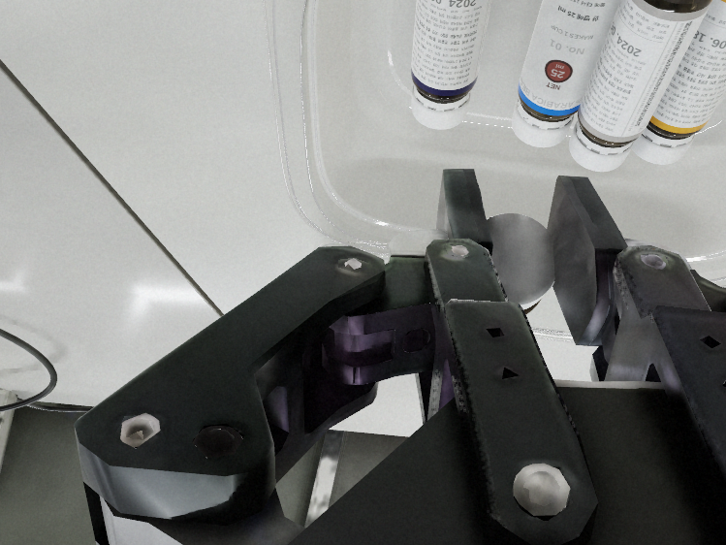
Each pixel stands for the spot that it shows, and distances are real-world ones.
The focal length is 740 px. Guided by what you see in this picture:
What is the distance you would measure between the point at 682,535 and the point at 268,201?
33.4 centimetres

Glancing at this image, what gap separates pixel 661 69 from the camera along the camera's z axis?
0.23m

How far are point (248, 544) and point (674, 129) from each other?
0.22m

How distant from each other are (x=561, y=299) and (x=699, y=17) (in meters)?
0.11

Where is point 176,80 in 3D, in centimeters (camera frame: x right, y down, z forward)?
(-8.2, -8.5, 32.7)

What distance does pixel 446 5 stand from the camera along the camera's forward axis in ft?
0.75

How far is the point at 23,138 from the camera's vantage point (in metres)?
0.39

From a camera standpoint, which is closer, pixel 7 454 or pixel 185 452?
pixel 185 452

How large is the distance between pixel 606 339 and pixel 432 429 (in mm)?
58

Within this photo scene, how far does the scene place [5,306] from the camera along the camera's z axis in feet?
1.97

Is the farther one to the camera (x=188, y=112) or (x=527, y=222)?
(x=188, y=112)

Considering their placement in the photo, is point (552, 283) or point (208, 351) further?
point (552, 283)

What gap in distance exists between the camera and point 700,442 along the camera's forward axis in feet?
0.28

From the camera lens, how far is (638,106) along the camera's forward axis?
24.0cm

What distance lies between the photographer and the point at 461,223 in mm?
143

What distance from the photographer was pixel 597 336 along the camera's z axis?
144 millimetres

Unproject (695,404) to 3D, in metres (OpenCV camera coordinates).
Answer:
(0.040, 0.016, 0.089)
